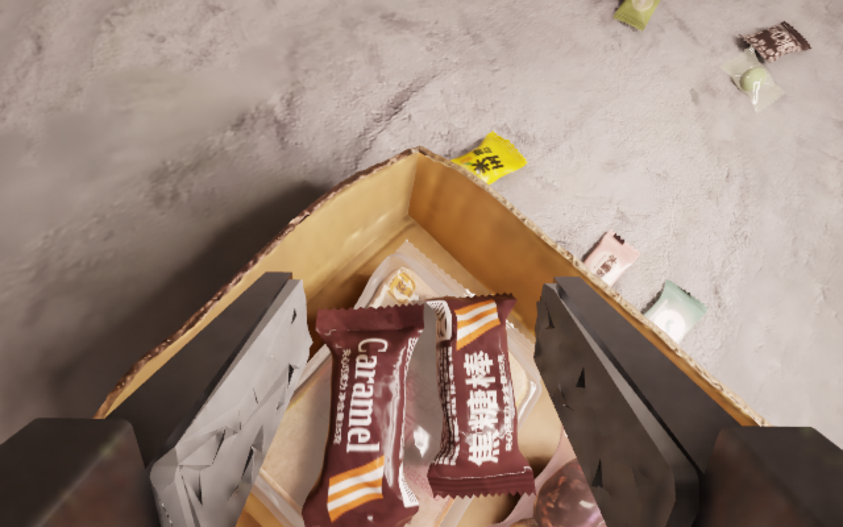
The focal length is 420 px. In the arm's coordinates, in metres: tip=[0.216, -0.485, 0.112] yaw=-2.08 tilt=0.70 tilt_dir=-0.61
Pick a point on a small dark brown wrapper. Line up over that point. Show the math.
Small dark brown wrapper: pixel (783, 37)
Where the gripper would land: (398, 366)
Error right in the image ~ 0.280 m
Error up in the image ~ 0.246 m
Image right, in the arm's axes = (cos(yaw), sin(yaw)) = (cos(-2.08), sin(-2.08)) = (-0.487, -0.873)
Image up, in the arm's axes = (-sin(yaw), cos(yaw)) = (0.873, -0.487)
Move = error right * image right + error up * image up = 0.280 * (-0.487, -0.873) + 0.246 * (0.873, -0.487) = (0.078, -0.364) m
New position = tip + move = (0.216, -0.485) + (0.078, -0.364) = (0.294, -0.849) m
Distance to move = sqrt(0.078**2 + (-0.364)**2) = 0.372 m
Lined up to begin with (within 0.02 m)? 0.372 >= 0.02, so no
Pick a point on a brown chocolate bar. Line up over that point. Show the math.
Brown chocolate bar: pixel (356, 473)
Where the gripper would land: (398, 366)
Error right in the image ~ -0.014 m
Error up in the image ~ -0.038 m
Image right, in the arm's axes = (cos(yaw), sin(yaw)) = (cos(-2.08), sin(-2.08)) = (-0.487, -0.873)
Image up, in the arm's axes = (-sin(yaw), cos(yaw)) = (0.873, -0.487)
Move = error right * image right + error up * image up = -0.014 * (-0.487, -0.873) + (-0.038) * (0.873, -0.487) = (-0.026, 0.031) m
New position = tip + move = (0.216, -0.485) + (-0.026, 0.031) = (0.190, -0.454) m
Distance to move = sqrt((-0.026)**2 + 0.031**2) = 0.040 m
Lined up to begin with (within 0.02 m)? 0.040 >= 0.02, so no
